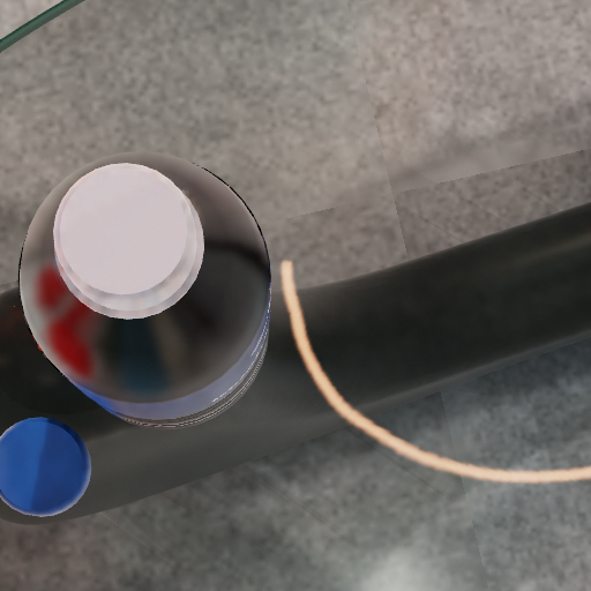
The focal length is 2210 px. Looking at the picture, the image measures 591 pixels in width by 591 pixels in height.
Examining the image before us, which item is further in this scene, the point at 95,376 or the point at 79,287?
the point at 95,376

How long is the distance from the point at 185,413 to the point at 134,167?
0.141 m

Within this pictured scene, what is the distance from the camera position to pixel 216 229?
50.8cm

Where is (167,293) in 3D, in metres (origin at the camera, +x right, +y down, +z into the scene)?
(-0.028, 0.000, 0.478)

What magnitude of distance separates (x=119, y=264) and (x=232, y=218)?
59 mm

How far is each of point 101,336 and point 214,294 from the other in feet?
0.090

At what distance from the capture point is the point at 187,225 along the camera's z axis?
0.468 m

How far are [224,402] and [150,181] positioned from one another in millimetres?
177

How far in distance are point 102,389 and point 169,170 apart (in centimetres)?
5.8

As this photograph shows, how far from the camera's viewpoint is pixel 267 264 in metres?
0.546

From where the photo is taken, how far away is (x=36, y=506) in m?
0.667

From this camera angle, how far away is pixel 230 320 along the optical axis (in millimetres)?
520

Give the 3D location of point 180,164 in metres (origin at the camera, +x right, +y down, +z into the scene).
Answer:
(-0.027, -0.031, 0.526)

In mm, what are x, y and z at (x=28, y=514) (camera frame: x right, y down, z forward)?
(-81, 66, 668)

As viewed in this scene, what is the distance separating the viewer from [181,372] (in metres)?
0.523

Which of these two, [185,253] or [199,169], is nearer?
[185,253]

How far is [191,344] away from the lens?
514mm

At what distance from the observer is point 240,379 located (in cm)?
59.7

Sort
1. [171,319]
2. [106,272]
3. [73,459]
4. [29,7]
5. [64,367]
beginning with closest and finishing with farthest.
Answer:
[106,272] → [171,319] → [64,367] → [73,459] → [29,7]

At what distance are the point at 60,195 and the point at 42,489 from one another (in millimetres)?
171

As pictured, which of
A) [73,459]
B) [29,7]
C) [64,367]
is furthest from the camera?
[29,7]

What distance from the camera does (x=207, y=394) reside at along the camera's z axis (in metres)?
0.564

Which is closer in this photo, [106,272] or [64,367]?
[106,272]
